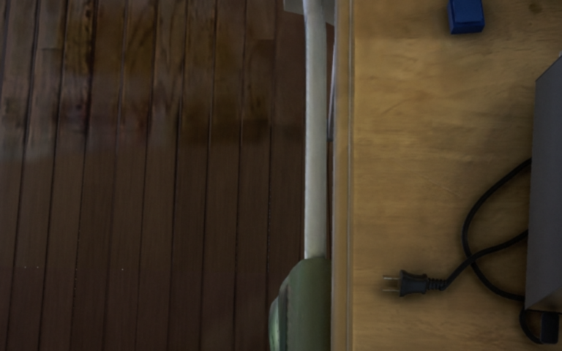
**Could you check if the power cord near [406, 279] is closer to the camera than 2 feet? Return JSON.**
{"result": false}

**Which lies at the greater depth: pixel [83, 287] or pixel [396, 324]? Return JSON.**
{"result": "pixel [83, 287]"}

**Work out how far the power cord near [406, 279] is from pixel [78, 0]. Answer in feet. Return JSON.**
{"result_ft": 4.2}

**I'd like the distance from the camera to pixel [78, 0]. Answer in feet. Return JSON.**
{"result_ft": 6.9}

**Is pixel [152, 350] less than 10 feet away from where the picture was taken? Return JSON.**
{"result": true}

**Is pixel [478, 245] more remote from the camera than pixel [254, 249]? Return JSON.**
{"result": false}

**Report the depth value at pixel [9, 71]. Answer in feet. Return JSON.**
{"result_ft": 6.7}

